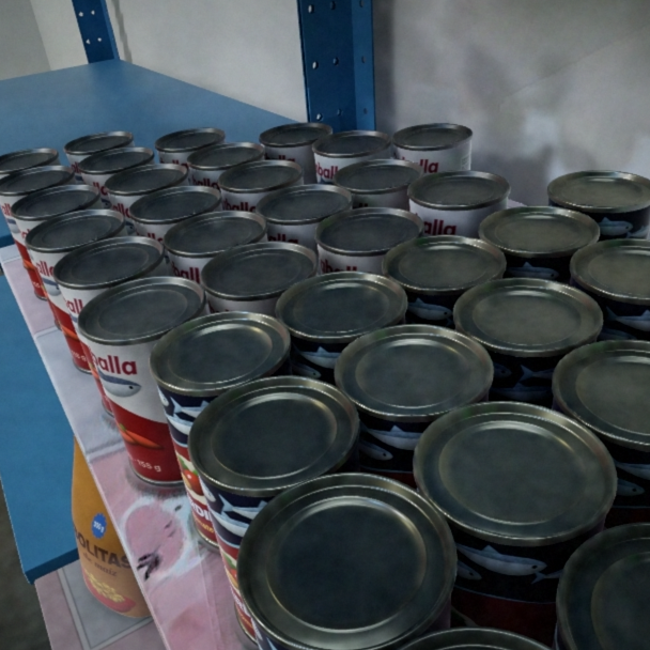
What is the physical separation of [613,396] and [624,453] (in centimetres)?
2.4

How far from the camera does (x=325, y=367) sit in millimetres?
252

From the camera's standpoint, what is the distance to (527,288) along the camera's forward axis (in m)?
0.263

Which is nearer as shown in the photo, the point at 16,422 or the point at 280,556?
the point at 280,556

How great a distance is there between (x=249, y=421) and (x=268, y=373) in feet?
0.079

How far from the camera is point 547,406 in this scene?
0.235 meters

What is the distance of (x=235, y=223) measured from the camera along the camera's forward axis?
36.0 centimetres

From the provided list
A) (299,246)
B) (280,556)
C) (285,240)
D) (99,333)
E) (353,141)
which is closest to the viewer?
(280,556)

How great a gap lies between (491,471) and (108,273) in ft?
0.727

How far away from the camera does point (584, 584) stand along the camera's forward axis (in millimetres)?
144

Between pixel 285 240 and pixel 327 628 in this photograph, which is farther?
pixel 285 240

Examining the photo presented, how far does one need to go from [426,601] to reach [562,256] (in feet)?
0.612

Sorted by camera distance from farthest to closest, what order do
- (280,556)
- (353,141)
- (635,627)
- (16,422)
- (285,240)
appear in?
(16,422)
(353,141)
(285,240)
(280,556)
(635,627)

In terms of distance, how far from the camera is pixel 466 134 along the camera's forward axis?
45.7 cm

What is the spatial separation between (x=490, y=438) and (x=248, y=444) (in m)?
0.075

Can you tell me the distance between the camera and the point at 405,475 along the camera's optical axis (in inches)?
8.43

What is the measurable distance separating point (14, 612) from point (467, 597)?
95.8 cm

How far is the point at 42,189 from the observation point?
17.34 inches

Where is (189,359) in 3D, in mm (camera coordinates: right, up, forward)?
(-52, -13, 245)

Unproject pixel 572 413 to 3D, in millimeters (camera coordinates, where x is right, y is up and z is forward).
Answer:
(75, -27, 192)

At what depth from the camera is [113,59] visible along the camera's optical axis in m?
1.436

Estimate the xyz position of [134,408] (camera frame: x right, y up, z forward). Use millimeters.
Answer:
(-84, -37, 280)

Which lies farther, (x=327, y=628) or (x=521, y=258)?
(x=521, y=258)
